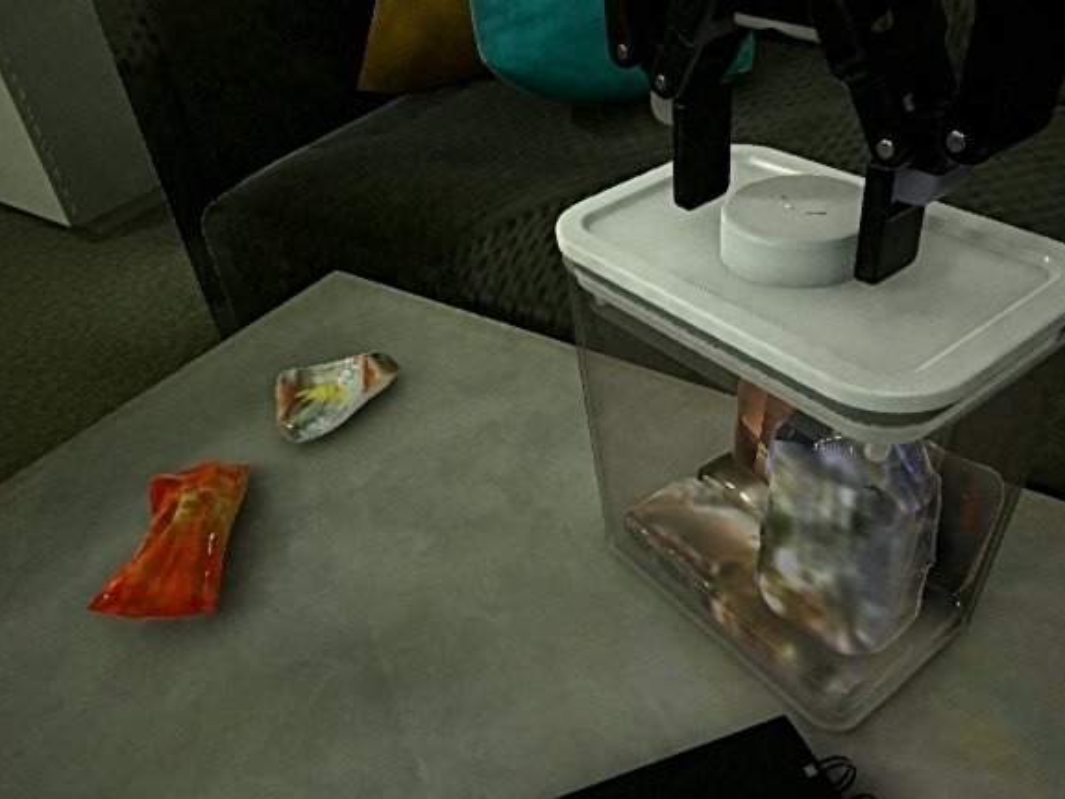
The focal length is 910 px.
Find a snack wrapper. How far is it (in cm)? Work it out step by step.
Location: (330, 404)
Opposite edges: (277, 409), (384, 386)
Apparent size = sqrt((384 - 277)^2 + (409 - 386)^2) = 109 px
True size ≈ 6.2 cm
Distance from the camera = focal length * true size / apparent size = 910 * 6.2 / 109 = 51.8 cm
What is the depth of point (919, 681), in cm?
35.0
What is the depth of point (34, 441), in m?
1.32
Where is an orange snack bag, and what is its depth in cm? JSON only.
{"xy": [163, 565], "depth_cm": 41.2}
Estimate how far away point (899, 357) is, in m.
0.25
